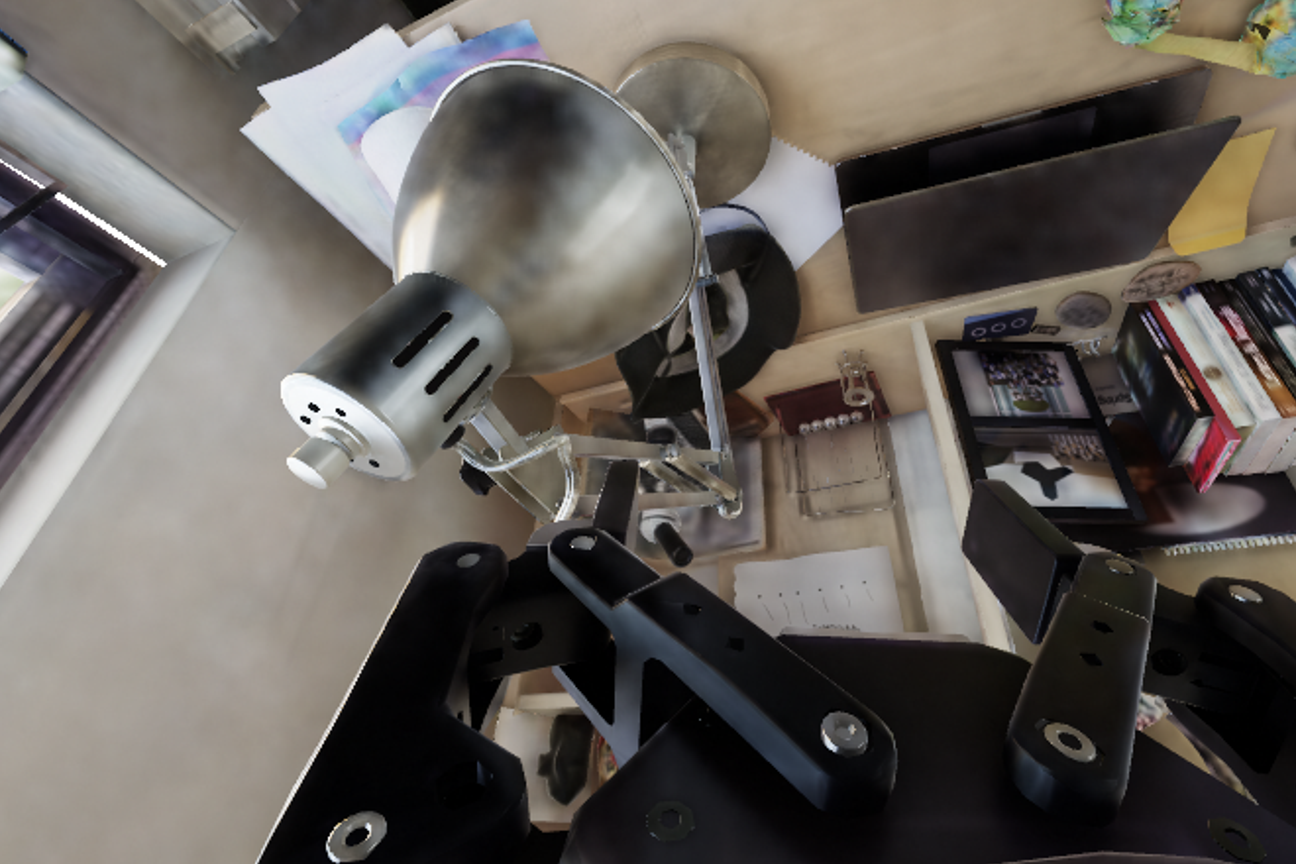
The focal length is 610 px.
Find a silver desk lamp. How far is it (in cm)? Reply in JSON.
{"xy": [539, 201], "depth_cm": 23.2}
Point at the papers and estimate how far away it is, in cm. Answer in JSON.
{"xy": [303, 103], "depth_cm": 62.5}
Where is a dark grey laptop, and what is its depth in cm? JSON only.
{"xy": [1012, 187], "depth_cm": 61.5}
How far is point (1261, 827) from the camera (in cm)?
6.9
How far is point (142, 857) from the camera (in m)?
0.555
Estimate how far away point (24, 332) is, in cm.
69.3
